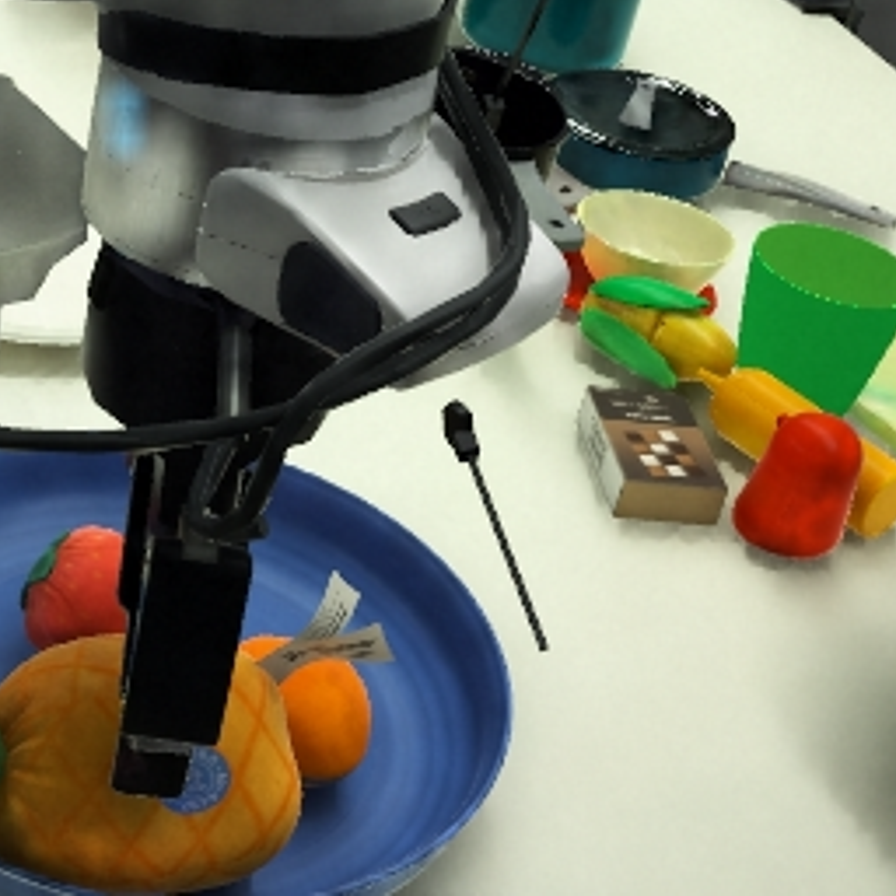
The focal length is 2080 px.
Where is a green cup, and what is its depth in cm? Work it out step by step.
Position in the image: (817, 271)
Opposite edges: (745, 277), (888, 346)
Span in pixels = sqrt((888 - 745)^2 + (346 - 277)^2) = 159 px
Real span ≈ 7.0 cm
Distance = focal length * real span / span in pixels = 2080 * 7.0 / 159 = 91.6 cm
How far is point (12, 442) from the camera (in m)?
0.468
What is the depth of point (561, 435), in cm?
95.2
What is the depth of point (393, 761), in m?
0.740
